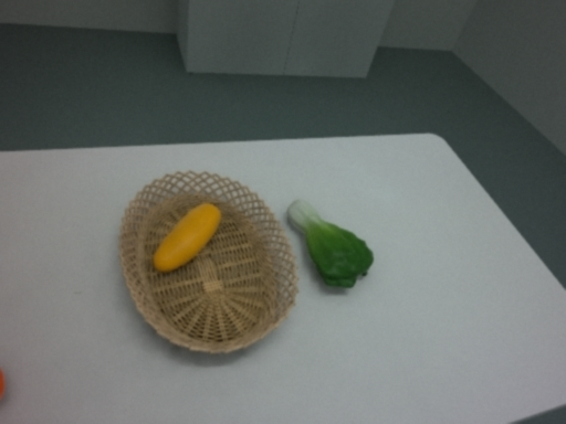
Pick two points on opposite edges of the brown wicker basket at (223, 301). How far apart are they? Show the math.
Real span ≈ 23.8 cm
Edges: (132, 299), (279, 221)
Span in pixels = √((279 - 132)² + (299 - 221)²) = 166 px
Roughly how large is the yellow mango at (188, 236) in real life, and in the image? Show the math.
Real span ≈ 12.4 cm
Edges: (160, 270), (215, 206)
Span in pixels = √((215 - 160)² + (270 - 206)²) = 84 px
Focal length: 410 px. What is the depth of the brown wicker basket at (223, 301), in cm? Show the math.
Depth = focal length · real span / span in pixels = 410 · 23.8 / 166 = 58.8 cm
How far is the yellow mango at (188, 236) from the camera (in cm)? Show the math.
Depth = focal length · real span / span in pixels = 410 · 12.4 / 84 = 60.5 cm
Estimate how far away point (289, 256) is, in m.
0.597
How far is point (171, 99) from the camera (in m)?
2.187
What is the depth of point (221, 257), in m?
0.627
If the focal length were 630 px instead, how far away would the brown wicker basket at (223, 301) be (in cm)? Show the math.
Depth = focal length · real span / span in pixels = 630 · 23.8 / 166 = 90.3 cm
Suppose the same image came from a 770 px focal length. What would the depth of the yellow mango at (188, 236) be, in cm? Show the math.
Depth = focal length · real span / span in pixels = 770 · 12.4 / 84 = 113.7 cm
